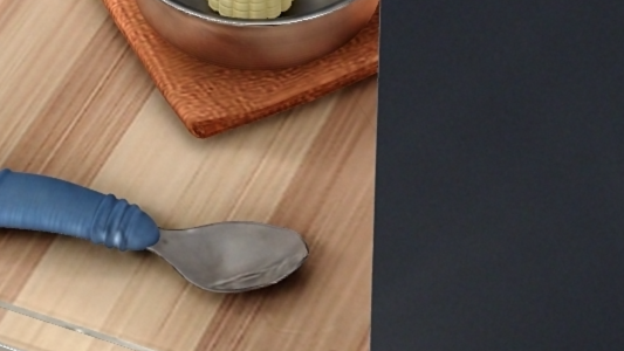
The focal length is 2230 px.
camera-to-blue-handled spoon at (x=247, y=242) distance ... 0.703 m
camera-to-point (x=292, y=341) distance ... 0.680 m
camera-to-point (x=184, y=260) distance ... 0.697 m
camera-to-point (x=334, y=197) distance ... 0.720 m
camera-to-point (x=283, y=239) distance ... 0.698 m
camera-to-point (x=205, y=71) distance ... 0.745 m
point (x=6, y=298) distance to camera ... 0.691 m
